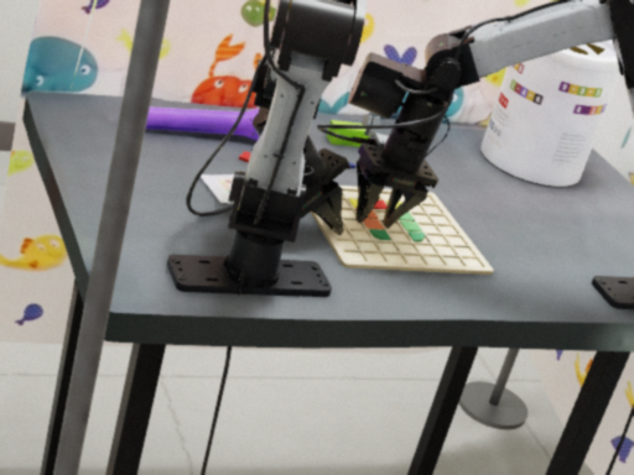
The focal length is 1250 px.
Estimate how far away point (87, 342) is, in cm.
107.9
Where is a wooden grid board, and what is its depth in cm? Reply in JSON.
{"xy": [359, 245], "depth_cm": 168.8}
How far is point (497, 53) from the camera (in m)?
1.606
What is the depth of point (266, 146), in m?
1.425
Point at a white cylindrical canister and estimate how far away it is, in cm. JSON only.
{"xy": [561, 135], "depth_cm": 199.8}
